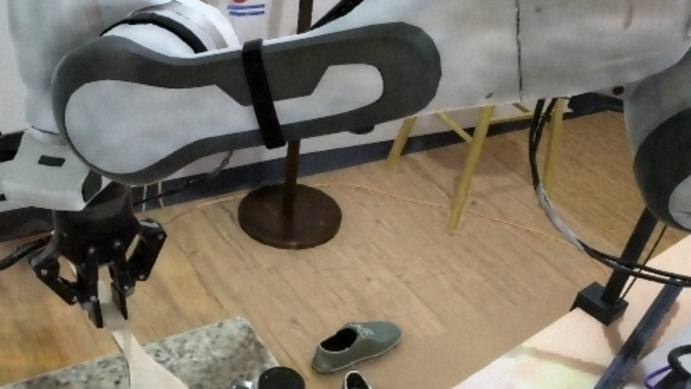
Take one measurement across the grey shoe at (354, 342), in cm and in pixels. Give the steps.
True size ≈ 12.1 cm
Edge pixels: (347, 323), (362, 363)
Size in the image = √((362 − 347)² + (363 − 323)²) = 43 px
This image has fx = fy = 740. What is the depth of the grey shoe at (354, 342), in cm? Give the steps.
Distance = focal length × true size ÷ size in the image = 740 × 12.1 ÷ 43 = 208.2 cm
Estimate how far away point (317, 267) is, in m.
2.406
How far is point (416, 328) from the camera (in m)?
2.227
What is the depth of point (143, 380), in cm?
71.1
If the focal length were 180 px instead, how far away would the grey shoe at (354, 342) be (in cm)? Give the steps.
Distance = focal length × true size ÷ size in the image = 180 × 12.1 ÷ 43 = 50.7 cm
